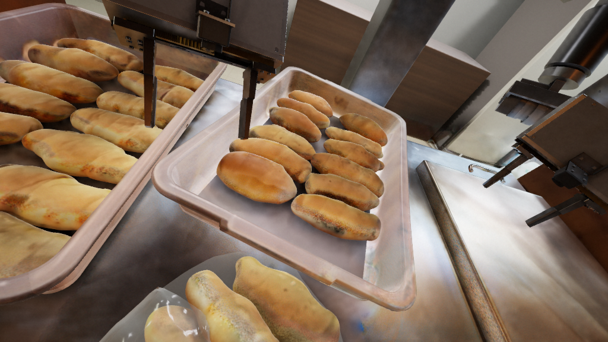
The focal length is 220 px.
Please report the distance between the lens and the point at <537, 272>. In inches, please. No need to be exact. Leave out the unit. 17
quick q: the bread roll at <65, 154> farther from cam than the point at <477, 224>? Nope
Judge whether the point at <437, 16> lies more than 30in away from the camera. Nope
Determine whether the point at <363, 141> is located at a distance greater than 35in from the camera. Nope
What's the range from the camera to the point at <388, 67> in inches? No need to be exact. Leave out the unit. 25
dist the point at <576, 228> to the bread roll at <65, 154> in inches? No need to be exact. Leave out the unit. 44
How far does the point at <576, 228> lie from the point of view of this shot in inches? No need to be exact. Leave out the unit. 24
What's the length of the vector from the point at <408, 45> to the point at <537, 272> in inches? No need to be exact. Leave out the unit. 23
